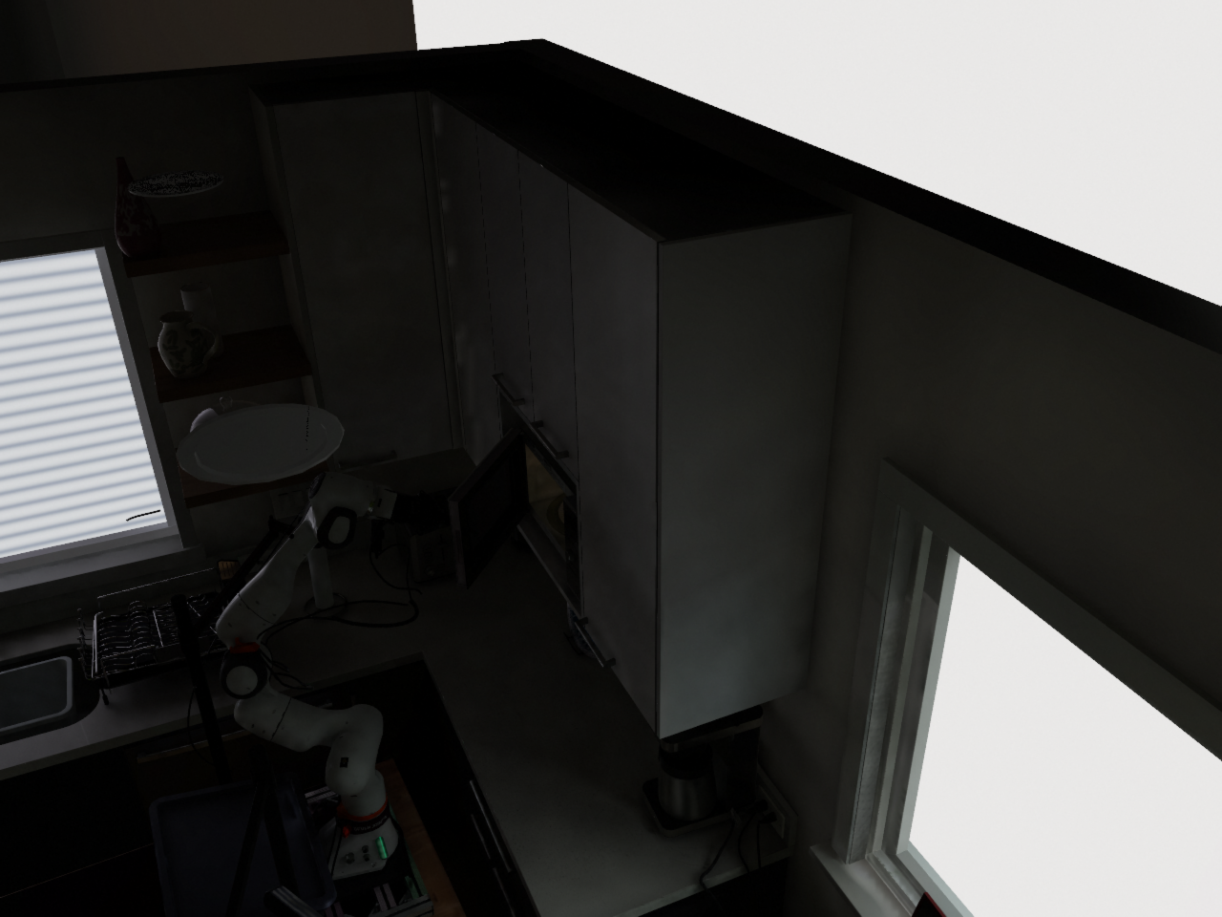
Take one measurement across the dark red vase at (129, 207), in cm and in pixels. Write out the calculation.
True size ≈ 22.3 cm
Endpoints: (117, 170), (146, 256)
Size in pixels = √((146 - 117)² + (256 - 170)²) = 91 px
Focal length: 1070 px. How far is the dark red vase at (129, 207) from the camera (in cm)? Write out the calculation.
Depth = focal length × true size / size in pixels = 1070 × 22.3 / 91 = 262.2 cm
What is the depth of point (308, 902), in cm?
243.4
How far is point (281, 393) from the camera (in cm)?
344.0
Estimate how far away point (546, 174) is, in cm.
217.2
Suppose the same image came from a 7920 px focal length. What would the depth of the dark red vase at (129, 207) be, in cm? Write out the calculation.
Depth = focal length × true size / size in pixels = 7920 × 22.3 / 91 = 1940.8 cm
